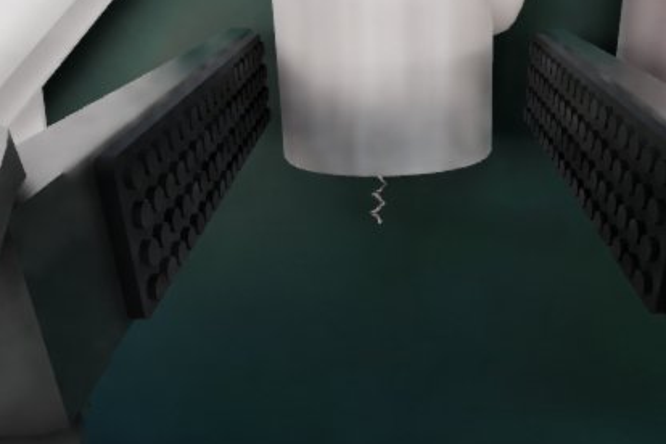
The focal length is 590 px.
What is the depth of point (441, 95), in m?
0.108
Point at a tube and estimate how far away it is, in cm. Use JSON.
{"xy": [409, 13], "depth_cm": 10.2}
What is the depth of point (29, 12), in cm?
11.8
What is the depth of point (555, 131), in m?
0.107
